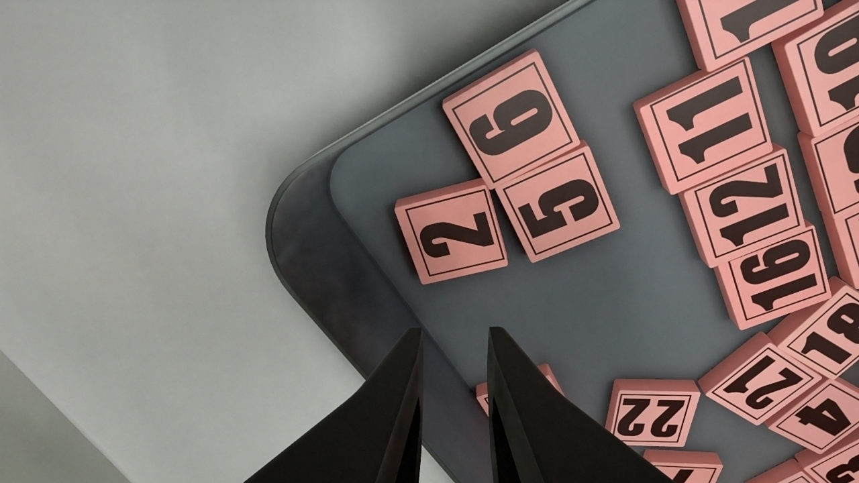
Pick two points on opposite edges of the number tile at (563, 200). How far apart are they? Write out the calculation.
Actual span ~ 3.0 cm
Edges: (512, 225), (603, 182)
Span in pixels = sqrt((603 - 512)**2 + (225 - 182)**2) = 101 px
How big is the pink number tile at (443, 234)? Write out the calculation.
Actual span ~ 3.0 cm
Edges: (407, 244), (497, 220)
Span in pixels = sqrt((497 - 407)**2 + (244 - 220)**2) = 93 px
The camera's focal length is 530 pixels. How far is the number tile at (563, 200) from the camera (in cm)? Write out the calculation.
Distance = focal length * actual span / span in pixels = 530 * 3.0 / 101 = 15.7 cm
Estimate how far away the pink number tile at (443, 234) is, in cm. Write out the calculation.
Distance = focal length * actual span / span in pixels = 530 * 3.0 / 93 = 17.1 cm
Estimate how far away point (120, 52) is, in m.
0.16
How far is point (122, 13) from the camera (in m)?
0.15
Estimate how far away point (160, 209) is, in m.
0.18
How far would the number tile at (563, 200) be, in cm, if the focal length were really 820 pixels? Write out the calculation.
Distance = focal length * actual span / span in pixels = 820 * 3.0 / 101 = 24.4 cm
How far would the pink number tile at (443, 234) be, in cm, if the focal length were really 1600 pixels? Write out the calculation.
Distance = focal length * actual span / span in pixels = 1600 * 3.0 / 93 = 51.6 cm
